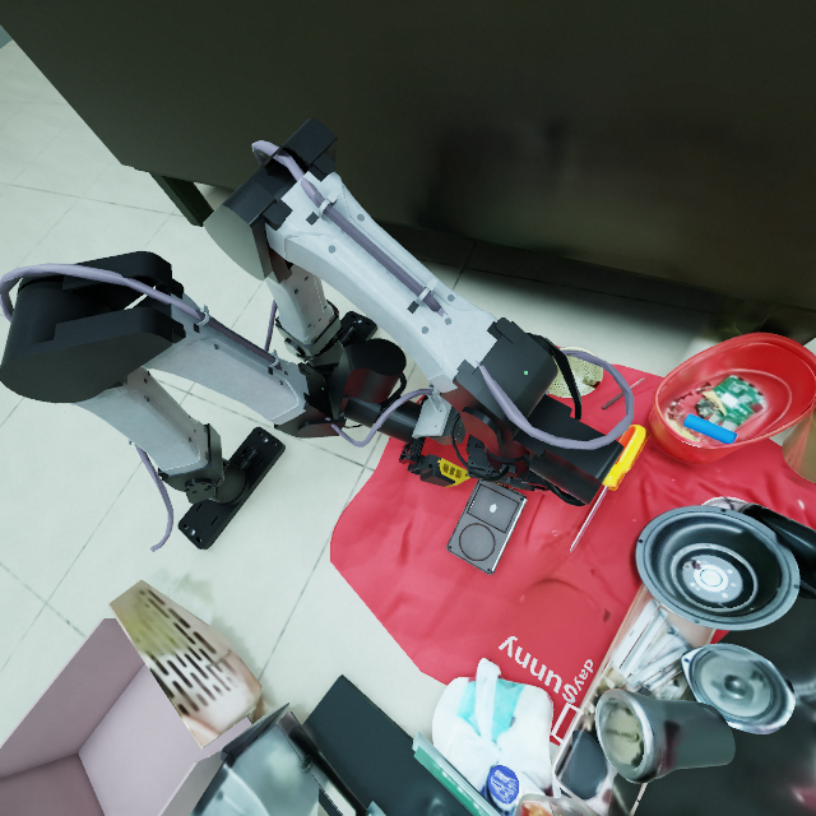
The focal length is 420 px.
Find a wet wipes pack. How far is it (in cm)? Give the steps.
Position in the image: (491, 754)
Edge pixels: (465, 777), (550, 696)
Apparent size = sqrt((550 - 465)**2 + (777 - 696)**2) = 117 px
Physical size ~ 12.2 cm
Depth = focal length * physical size / apparent size = 420 * 12.2 / 117 = 43.8 cm
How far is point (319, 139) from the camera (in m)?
0.290
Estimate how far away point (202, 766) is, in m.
0.437
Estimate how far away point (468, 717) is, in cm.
46.8
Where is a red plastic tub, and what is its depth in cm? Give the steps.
Position in the image: (791, 389)
Edge pixels: (711, 347), (753, 443)
Apparent size = sqrt((753 - 711)**2 + (443 - 347)**2) = 105 px
Physical size ~ 12.3 cm
Depth = focal length * physical size / apparent size = 420 * 12.3 / 105 = 49.2 cm
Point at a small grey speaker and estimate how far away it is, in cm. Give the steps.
Position in the image: (756, 686)
Edge pixels: (717, 710), (758, 655)
Apparent size = sqrt((758 - 717)**2 + (710 - 655)**2) = 69 px
Physical size ~ 6.7 cm
Depth = focal length * physical size / apparent size = 420 * 6.7 / 69 = 40.8 cm
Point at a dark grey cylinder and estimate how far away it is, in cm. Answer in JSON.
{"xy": [699, 735], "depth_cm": 36.6}
